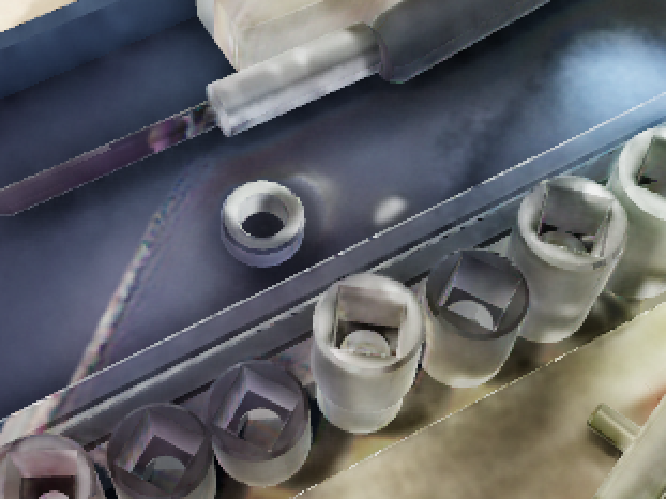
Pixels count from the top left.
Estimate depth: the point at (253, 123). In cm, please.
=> 30.7
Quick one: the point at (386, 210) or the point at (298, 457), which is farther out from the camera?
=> point at (386, 210)
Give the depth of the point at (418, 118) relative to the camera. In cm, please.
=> 32.2
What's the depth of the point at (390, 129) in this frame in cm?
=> 32.0
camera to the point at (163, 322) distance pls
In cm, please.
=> 29.2
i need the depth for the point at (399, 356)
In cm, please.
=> 25.0
